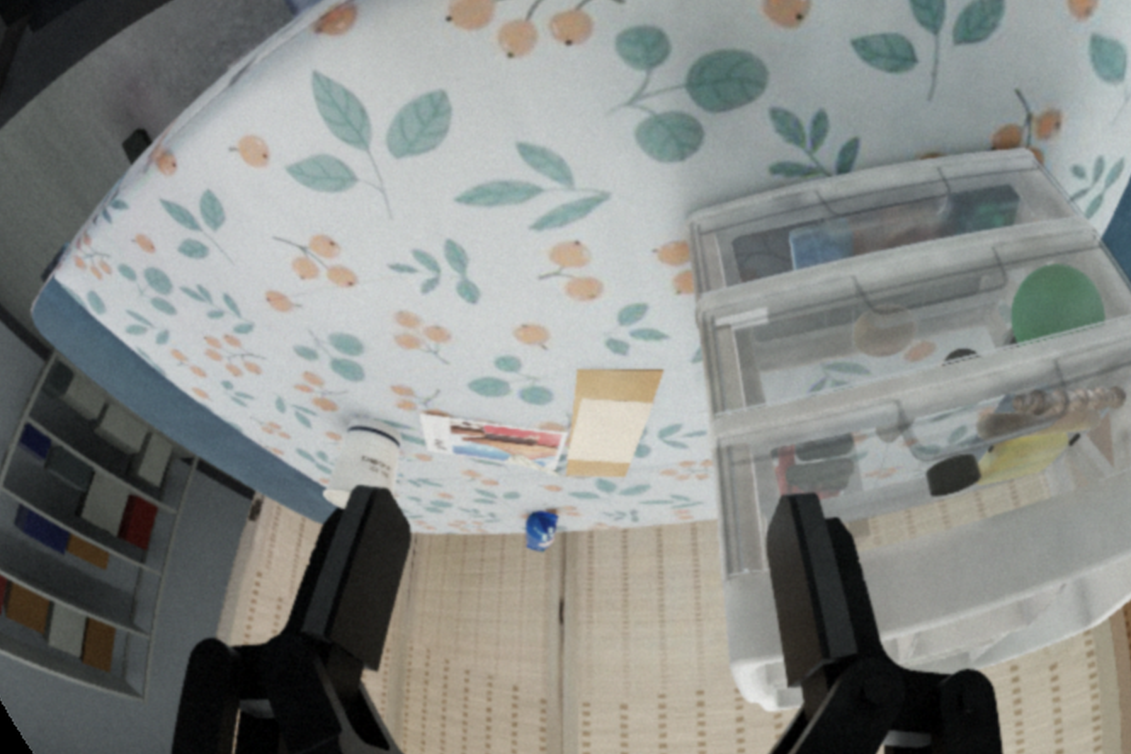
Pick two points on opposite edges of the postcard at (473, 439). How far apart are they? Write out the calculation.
Real size ≈ 14.0 cm
Endpoints: (423, 433), (561, 451)
Size in pixels = √((561 − 423)² + (451 − 433)²) = 139 px
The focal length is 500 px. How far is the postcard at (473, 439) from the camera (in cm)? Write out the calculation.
Distance = focal length × real size / size in pixels = 500 × 14.0 / 139 = 50.4 cm
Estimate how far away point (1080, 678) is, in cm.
41.8
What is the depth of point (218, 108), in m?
0.18
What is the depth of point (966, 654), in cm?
20.1
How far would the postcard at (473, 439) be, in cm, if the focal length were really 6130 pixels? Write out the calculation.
Distance = focal length × real size / size in pixels = 6130 × 14.0 / 139 = 617.4 cm
